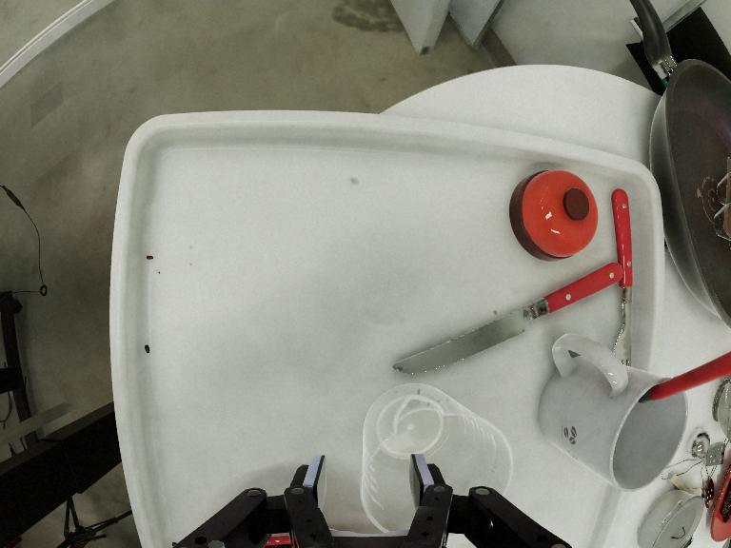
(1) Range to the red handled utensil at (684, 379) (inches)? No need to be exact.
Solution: About 6 inches from the camera.
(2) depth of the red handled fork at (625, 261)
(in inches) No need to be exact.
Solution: It's 10 inches away.
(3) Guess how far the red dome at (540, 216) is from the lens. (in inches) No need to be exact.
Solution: The depth is 9 inches.
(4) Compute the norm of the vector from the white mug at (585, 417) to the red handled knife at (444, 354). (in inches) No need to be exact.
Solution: The distance is about 4 inches.
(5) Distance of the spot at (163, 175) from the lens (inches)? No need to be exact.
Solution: Depth: 9 inches.
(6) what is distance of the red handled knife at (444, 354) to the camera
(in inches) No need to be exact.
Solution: Looks like 10 inches.
